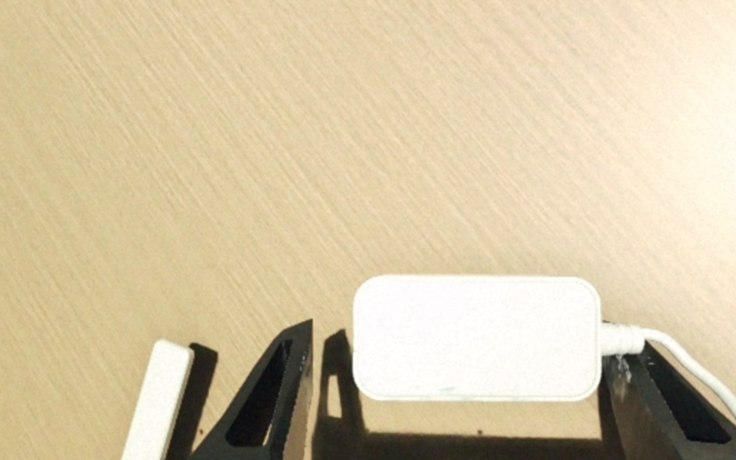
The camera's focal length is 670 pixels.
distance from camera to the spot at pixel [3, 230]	27.9 cm
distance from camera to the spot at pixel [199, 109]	24.2 cm
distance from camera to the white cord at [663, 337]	15.1 cm
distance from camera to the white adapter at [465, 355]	14.8 cm
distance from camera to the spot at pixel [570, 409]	18.6 cm
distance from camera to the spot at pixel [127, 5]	25.6 cm
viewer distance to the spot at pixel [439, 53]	20.6 cm
